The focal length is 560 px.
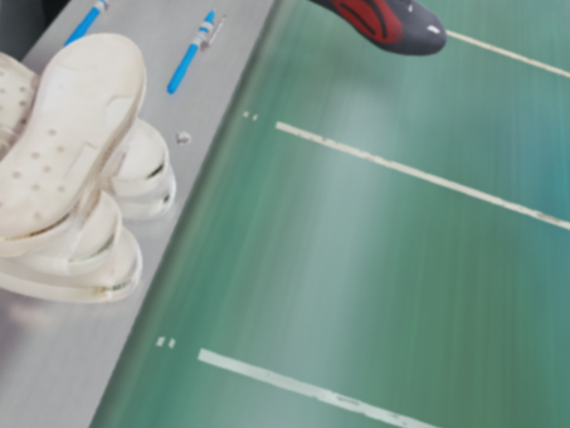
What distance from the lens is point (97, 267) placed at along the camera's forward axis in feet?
1.614

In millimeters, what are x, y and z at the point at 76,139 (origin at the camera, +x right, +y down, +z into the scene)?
(-189, -68, 506)

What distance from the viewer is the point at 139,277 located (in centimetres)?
50.2

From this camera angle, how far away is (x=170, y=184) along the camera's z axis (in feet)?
1.829

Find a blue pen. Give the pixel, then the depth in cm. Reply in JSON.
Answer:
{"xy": [102, 6], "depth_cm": 70.7}

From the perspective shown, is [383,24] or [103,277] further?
[383,24]

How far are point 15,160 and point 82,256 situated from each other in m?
0.098

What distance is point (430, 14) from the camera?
741mm

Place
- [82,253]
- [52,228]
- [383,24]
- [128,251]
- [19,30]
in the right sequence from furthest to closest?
1. [19,30]
2. [383,24]
3. [128,251]
4. [82,253]
5. [52,228]

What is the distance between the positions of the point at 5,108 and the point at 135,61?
0.137 meters

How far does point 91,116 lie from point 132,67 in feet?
0.277

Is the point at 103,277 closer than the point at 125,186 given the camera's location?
Yes

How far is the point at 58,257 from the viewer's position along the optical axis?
45.6 cm

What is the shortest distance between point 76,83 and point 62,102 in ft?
0.095

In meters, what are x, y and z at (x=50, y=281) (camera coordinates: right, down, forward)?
(-0.201, 0.058, 0.472)

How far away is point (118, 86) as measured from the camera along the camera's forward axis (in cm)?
56.0

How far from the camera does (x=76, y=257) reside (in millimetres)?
463

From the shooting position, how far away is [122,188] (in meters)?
0.523
